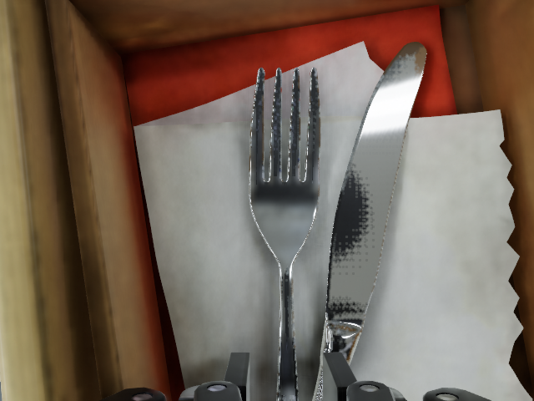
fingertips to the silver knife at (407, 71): 125 millimetres
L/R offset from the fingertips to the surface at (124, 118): Left by 62 millimetres
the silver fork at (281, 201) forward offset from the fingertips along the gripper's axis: 11 millimetres
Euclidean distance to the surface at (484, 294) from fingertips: 81 millimetres
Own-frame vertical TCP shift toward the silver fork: Up
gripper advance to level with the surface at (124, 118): 11 millimetres
